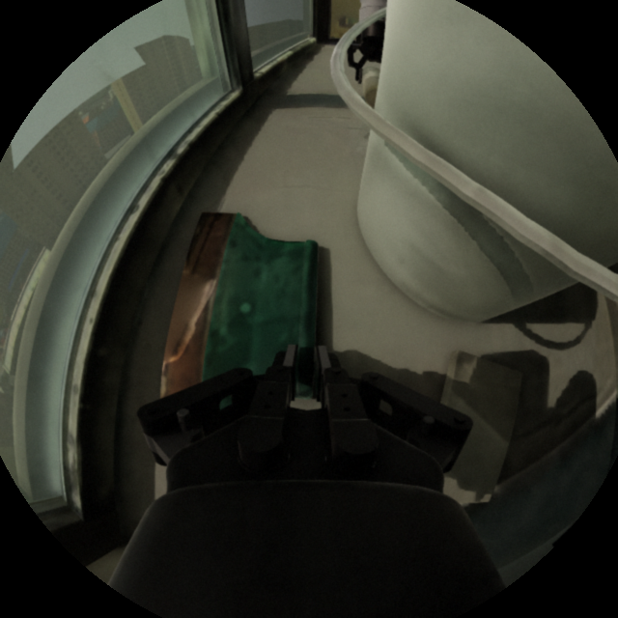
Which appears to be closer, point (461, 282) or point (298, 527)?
point (298, 527)

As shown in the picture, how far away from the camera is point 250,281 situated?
187mm

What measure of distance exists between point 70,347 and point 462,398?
1.067ft

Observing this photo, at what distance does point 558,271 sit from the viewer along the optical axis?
0.073m

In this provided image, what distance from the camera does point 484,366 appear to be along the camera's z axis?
0.520ft

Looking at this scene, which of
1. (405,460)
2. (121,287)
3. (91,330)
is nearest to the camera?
(405,460)

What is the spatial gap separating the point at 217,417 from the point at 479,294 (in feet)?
0.554

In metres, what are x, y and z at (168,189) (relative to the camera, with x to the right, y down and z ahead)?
(-0.150, -0.128, 0.198)

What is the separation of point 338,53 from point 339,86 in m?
0.051

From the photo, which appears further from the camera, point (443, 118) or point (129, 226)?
point (129, 226)

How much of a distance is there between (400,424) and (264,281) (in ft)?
0.473

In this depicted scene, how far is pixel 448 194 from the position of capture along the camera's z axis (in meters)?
0.093

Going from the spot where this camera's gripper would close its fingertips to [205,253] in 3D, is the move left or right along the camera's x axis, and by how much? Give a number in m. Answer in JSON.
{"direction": "left", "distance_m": 0.095}

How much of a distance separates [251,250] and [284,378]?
13.0cm

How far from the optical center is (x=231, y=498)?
22mm

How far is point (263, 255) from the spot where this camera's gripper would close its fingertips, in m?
0.100

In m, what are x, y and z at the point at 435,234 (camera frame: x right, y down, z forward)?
(0.074, -0.044, 0.120)

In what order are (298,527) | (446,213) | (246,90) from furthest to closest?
1. (246,90)
2. (446,213)
3. (298,527)

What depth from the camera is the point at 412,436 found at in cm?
7.4

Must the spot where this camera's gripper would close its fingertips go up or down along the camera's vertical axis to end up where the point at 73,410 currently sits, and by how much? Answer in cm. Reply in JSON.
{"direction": "down", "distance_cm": 4.5}

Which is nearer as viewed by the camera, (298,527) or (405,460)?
(298,527)

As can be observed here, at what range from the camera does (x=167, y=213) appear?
8.21 inches

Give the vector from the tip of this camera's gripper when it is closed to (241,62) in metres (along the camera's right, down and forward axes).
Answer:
(-0.112, -0.453, 0.076)

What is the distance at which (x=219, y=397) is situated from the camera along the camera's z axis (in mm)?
89

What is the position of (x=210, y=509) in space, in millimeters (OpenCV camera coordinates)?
(-13, 26, 21)

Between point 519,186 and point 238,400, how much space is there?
156 mm

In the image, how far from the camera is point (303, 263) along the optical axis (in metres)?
0.190
